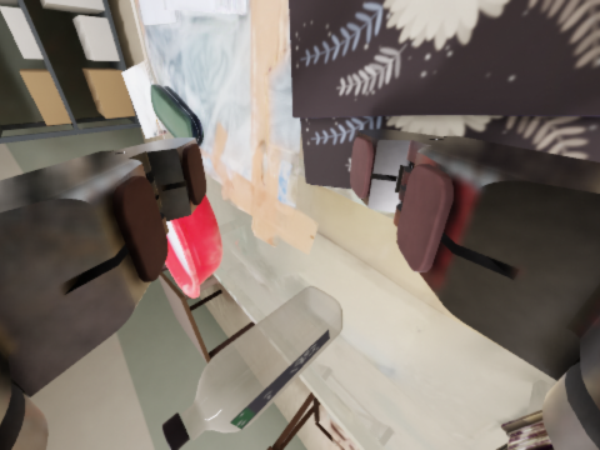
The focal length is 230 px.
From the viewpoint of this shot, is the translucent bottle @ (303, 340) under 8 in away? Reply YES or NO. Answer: NO
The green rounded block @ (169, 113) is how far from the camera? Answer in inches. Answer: 18 in
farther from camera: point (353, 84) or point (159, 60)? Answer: point (159, 60)
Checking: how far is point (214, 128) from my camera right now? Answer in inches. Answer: 16 in
